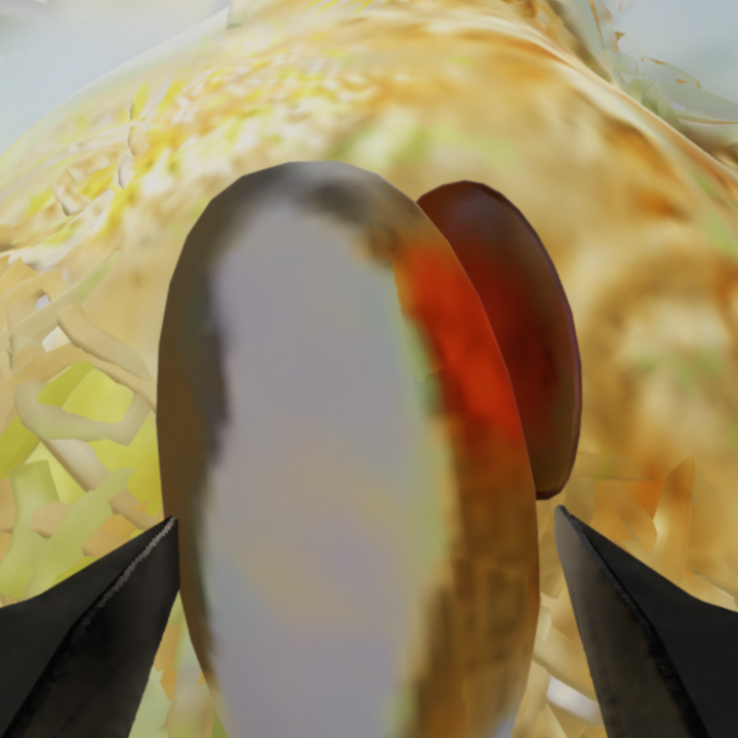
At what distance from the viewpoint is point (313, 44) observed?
15.9 cm

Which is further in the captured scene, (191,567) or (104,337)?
(104,337)

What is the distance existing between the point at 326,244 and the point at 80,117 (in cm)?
13.4

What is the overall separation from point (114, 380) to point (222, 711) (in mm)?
53

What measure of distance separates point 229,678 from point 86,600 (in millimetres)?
27

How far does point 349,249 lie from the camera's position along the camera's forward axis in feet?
0.286

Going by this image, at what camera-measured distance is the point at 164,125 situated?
16.2 cm

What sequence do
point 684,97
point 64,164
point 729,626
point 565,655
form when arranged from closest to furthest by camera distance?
point 729,626
point 565,655
point 64,164
point 684,97

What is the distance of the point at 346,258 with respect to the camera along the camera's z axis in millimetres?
87

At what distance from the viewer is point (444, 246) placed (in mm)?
93

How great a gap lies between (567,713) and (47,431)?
0.298 feet

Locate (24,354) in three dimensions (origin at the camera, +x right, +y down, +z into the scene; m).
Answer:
(-0.060, -0.003, 0.135)

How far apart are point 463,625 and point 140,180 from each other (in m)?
0.102

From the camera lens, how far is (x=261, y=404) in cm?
8.7

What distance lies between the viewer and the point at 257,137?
0.426 ft

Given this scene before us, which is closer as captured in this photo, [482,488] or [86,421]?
[482,488]

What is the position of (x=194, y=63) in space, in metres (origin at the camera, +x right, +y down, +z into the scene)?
(-0.043, -0.076, 0.185)

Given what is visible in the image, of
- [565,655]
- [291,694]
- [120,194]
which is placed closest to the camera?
[291,694]

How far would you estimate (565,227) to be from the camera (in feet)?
0.395

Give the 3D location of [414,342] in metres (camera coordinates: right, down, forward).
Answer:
(0.005, -0.003, 0.086)

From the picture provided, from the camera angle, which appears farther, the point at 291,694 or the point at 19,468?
the point at 19,468

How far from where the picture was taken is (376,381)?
0.283ft
